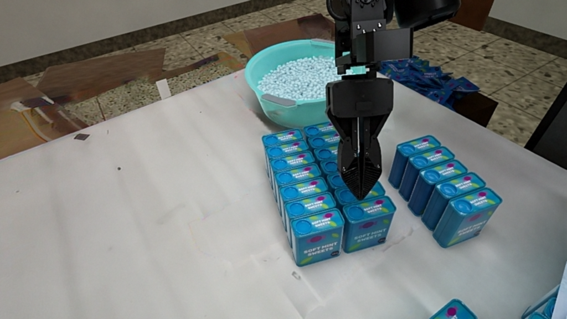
The range from the camera to the spot at (396, 50) is 300 mm.
From the camera's viewpoint, the farther of the spot at (526, 313) and the spot at (430, 73) is the spot at (430, 73).
The spot at (565, 131) is at a depth of 693 mm.
Of the spot at (250, 80) and the spot at (305, 225), the lower depth value goes to the spot at (305, 225).
The segment joining the spot at (526, 313) and the spot at (565, 131) has a length of 444 mm.
The z-distance from the camera to the spot at (297, 195) is 548 mm.
